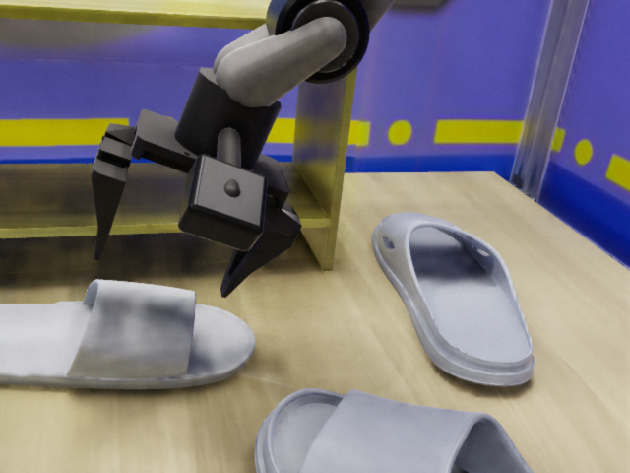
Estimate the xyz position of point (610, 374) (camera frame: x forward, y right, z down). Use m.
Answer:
(0.517, 0.238, 0.111)

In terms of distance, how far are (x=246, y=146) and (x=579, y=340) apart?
0.347 meters

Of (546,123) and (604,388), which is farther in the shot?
(546,123)

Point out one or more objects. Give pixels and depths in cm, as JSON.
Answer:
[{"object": "light grey blue slipper", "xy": [189, 341], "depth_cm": 45.0}]

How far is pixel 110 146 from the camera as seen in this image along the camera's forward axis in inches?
16.20

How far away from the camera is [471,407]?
0.467 metres

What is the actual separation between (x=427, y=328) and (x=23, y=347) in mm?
309

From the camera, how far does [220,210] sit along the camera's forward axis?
13.01 inches

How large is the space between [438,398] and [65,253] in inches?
14.72

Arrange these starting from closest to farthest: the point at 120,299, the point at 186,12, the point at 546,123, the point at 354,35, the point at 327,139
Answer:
the point at 354,35
the point at 120,299
the point at 186,12
the point at 327,139
the point at 546,123

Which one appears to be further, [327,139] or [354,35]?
[327,139]

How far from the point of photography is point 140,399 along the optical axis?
443 millimetres

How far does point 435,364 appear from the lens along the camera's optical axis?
49.9 centimetres

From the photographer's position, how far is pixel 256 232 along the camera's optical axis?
337 mm

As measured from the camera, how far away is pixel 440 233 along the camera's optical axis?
27.40 inches

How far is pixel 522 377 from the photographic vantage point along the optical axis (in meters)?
0.482

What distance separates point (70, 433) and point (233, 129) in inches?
8.62

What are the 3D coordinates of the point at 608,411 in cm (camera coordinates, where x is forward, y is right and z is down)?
(47.6, 21.8, 13.0)
